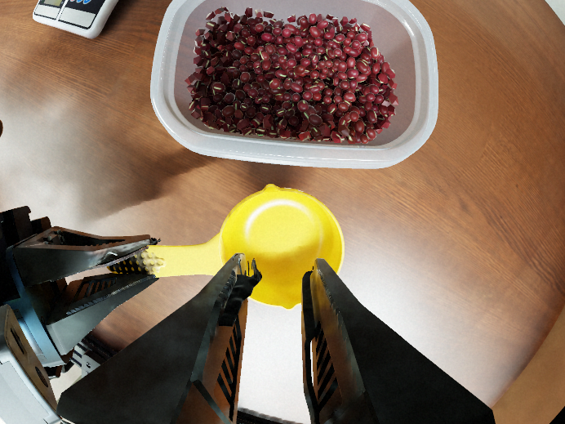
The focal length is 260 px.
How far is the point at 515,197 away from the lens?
0.205 meters

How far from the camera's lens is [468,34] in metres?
0.174

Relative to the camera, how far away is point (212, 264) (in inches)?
5.21

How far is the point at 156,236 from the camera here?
8.11 inches

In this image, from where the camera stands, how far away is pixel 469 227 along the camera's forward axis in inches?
8.24

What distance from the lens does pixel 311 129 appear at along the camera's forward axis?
15.1 cm

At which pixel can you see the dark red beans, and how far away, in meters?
(218,35), 0.136 meters

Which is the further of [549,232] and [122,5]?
[549,232]

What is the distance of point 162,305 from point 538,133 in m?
0.461

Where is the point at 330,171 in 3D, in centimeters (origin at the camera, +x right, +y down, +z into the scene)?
(3.7, -3.1, 19.9)

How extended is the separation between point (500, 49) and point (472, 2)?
2.42 inches

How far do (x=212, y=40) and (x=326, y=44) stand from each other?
77 mm

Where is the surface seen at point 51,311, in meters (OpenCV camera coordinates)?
(-0.132, 0.059, 0.099)

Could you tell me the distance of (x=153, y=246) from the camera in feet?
0.445

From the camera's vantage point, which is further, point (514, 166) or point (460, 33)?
point (514, 166)

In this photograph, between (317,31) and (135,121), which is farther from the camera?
(135,121)

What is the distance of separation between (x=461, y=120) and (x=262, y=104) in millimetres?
184

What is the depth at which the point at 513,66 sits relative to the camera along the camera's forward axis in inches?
7.02
